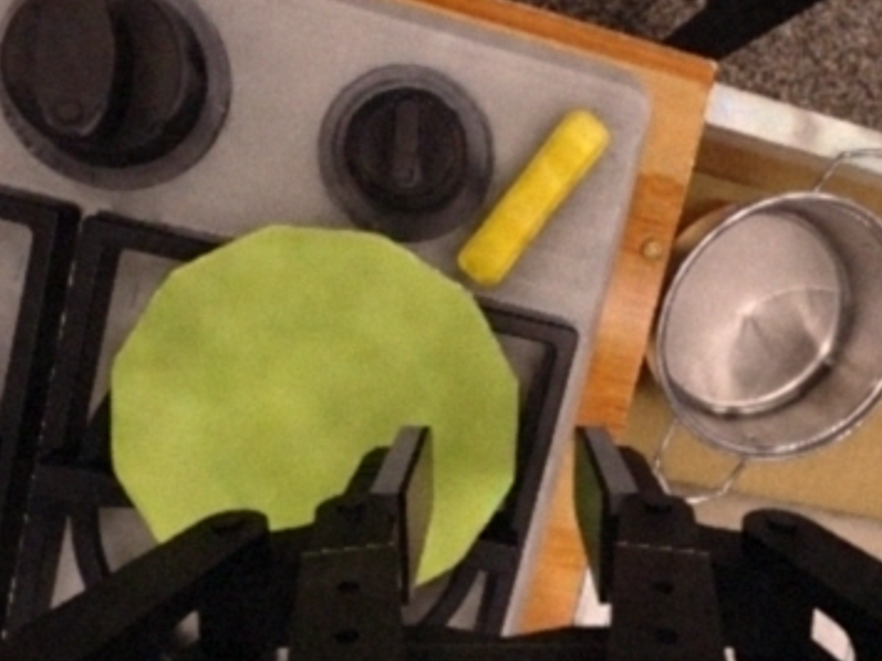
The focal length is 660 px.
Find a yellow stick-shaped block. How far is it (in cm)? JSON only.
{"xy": [481, 266], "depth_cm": 18.1}
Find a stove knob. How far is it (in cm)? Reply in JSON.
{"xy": [132, 50], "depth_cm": 16.4}
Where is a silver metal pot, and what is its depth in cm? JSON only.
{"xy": [759, 352], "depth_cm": 26.3}
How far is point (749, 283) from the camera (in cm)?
25.5
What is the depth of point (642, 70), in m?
0.204
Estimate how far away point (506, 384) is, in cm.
16.8
